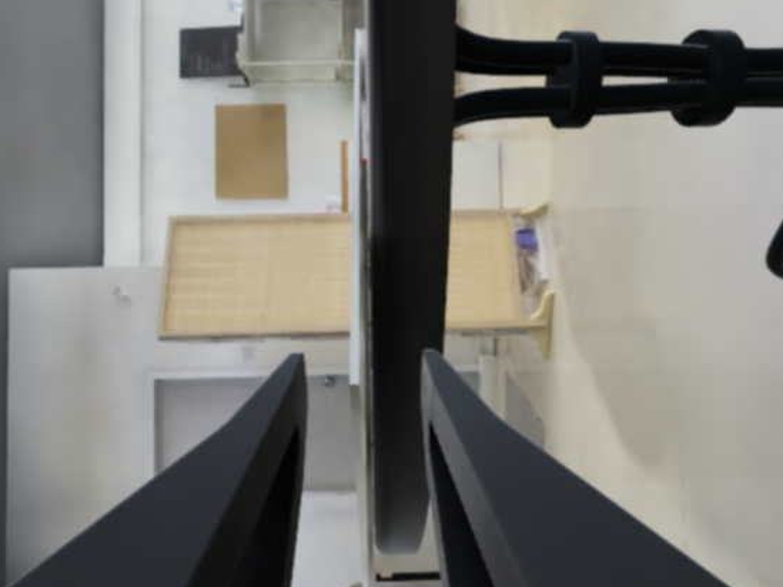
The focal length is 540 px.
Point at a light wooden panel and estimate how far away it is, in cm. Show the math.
Position in the image: (345, 329)
Edges: (253, 213), (255, 341)
Size in pixels = sqrt((255 - 253)^2 + (341 - 213)^2) = 128 px
Physical size: about 51.9 cm
Depth = focal length * physical size / size in pixels = 540 * 51.9 / 128 = 219.0 cm
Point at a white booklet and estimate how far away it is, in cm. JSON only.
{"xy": [355, 386], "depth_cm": 11.0}
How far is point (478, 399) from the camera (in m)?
0.087
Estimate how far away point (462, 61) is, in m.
0.479
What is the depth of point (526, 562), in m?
0.051
